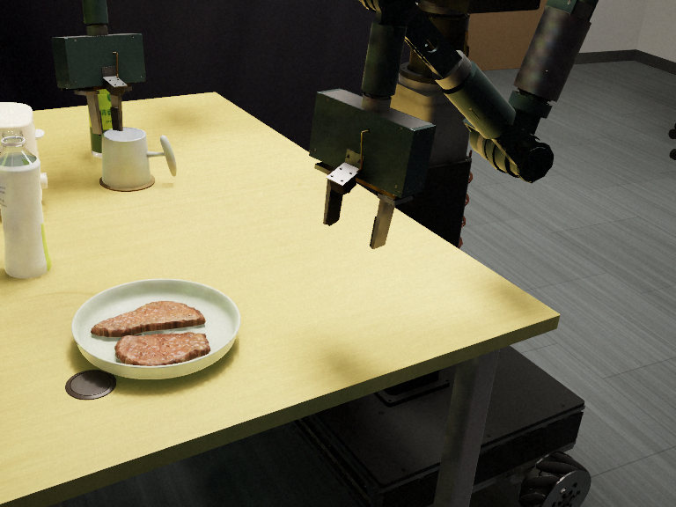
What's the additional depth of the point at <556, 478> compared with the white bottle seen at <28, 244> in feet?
1.9 feet.

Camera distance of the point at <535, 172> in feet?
3.7 feet.

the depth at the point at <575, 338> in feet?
8.3 feet.

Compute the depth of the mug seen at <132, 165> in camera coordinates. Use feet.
4.8 feet.

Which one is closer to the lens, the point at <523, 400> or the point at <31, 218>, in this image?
The point at <31, 218>.

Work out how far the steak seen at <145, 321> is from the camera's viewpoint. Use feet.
3.5 feet.

